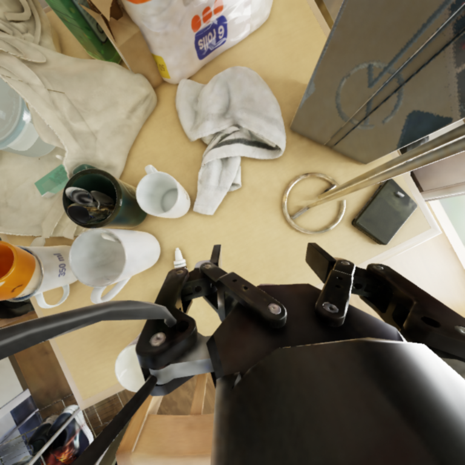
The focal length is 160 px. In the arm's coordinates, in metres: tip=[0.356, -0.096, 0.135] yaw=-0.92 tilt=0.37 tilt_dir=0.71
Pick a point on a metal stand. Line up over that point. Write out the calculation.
Metal stand: pixel (402, 158)
Going straight down, the gripper lands at: (249, 240)
Offset right in the image ~ 0.147 m
Offset up in the image ~ 0.086 m
Image right, in the arm's axes = (cos(yaw), sin(yaw)) = (cos(-0.92), sin(-0.92)) = (0.606, -0.796)
Image up, in the arm's axes = (-sin(yaw), cos(yaw)) = (0.796, 0.606)
Move = offset right * image right + offset up * image up = 0.147 * (0.606, -0.796) + 0.086 * (0.796, 0.606) = (0.158, -0.065) m
Target = tip + move = (0.356, -0.096) + (0.158, -0.065) = (0.514, -0.161) m
Length of the move = sqrt(0.158**2 + (-0.065)**2) = 0.171 m
Already lined up (within 0.02 m)? 0.171 >= 0.02, so no
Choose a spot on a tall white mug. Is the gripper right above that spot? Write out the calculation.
Tall white mug: pixel (105, 257)
Going straight down, the gripper lands at: (249, 240)
Offset right in the image ~ -0.274 m
Offset up in the image ~ -0.024 m
Image right, in the arm's axes = (cos(yaw), sin(yaw)) = (cos(-0.92), sin(-0.92)) = (0.606, -0.796)
Image up, in the arm's axes = (-sin(yaw), cos(yaw)) = (0.796, 0.606)
Move = offset right * image right + offset up * image up = -0.274 * (0.606, -0.796) + (-0.024) * (0.796, 0.606) = (-0.185, 0.204) m
Target = tip + move = (0.356, -0.096) + (-0.185, 0.204) = (0.171, 0.108) m
Length of the move = sqrt((-0.185)**2 + 0.204**2) = 0.275 m
Lined up (within 0.02 m)? 0.275 >= 0.02, so no
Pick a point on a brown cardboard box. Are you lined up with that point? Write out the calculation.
Brown cardboard box: pixel (116, 33)
Going straight down, the gripper lands at: (249, 240)
Offset right in the image ~ -0.222 m
Offset up in the image ~ 0.362 m
Image right, in the arm's axes = (cos(yaw), sin(yaw)) = (cos(-0.92), sin(-0.92)) = (0.606, -0.796)
Image up, in the arm's axes = (-sin(yaw), cos(yaw)) = (0.796, 0.606)
Move = offset right * image right + offset up * image up = -0.222 * (0.606, -0.796) + 0.362 * (0.796, 0.606) = (0.154, 0.396) m
Target = tip + move = (0.356, -0.096) + (0.154, 0.396) = (0.510, 0.300) m
Length of the move = sqrt(0.154**2 + 0.396**2) = 0.425 m
Lined up (within 0.02 m)? 0.425 >= 0.02, so no
